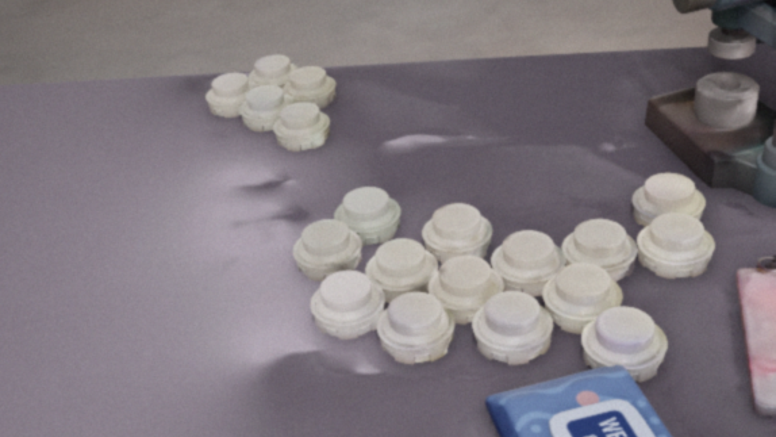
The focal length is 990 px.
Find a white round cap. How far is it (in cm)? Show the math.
Pixel: (680, 257)
Edges: (638, 245), (715, 245)
Apparent size = 715 − 638 = 77 px
True size ≈ 6.5 cm
Depth = focal length × true size / apparent size = 990 × 6.5 / 77 = 83.6 cm
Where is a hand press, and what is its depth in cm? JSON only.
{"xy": [700, 119], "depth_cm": 100.2}
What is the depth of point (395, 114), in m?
1.163
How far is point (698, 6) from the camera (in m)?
0.887
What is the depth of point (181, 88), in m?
1.284
